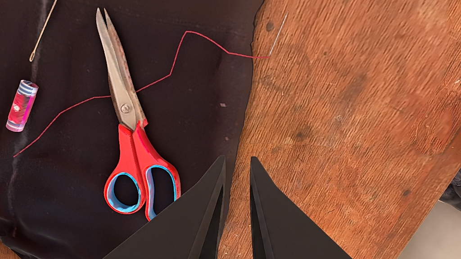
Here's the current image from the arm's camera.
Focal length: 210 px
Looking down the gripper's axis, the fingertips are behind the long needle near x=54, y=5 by 10.7 cm.
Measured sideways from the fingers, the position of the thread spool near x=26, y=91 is 18.8 cm to the left.
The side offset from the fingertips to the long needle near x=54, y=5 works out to 15.4 cm to the left.
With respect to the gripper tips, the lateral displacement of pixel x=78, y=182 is 16.7 cm to the left.
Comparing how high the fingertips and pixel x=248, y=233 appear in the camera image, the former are higher.
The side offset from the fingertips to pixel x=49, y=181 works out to 19.9 cm to the left.
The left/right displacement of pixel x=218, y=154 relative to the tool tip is 2.0 cm to the left.
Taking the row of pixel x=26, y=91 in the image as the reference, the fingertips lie below it.
